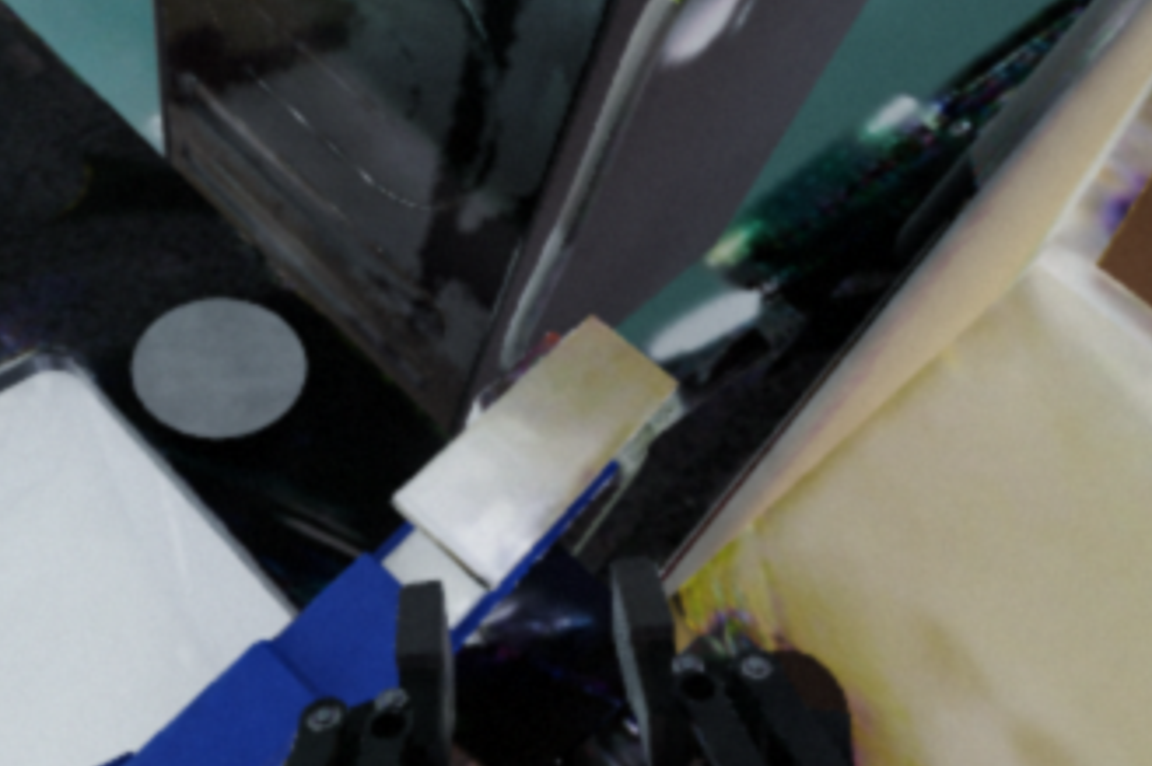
Input: Which of the tap and the grey disc is the camera farther from?
Output: grey disc
Input: Planning a pinch grasp on the grey disc: how wide is it? In mm, please.
Output: 74
Input: How far off is the grey disc seen at column 215, row 393 from the tap seen at column 561, row 435? In mm, please.
Output: 196
